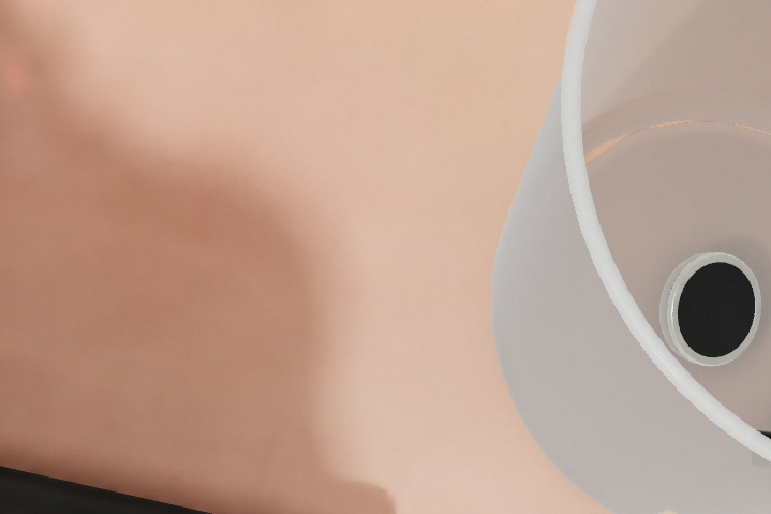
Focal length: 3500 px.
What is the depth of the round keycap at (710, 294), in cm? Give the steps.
Real size ~ 1.6 cm
Endpoints: (710, 252), (710, 365)
Size in the image = 365 - 252 = 113 px
Depth = focal length * real size / size in the image = 3500 * 1.6 / 113 = 49.6 cm
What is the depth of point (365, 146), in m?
0.51
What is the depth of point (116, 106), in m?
0.51
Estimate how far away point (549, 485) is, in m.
0.51
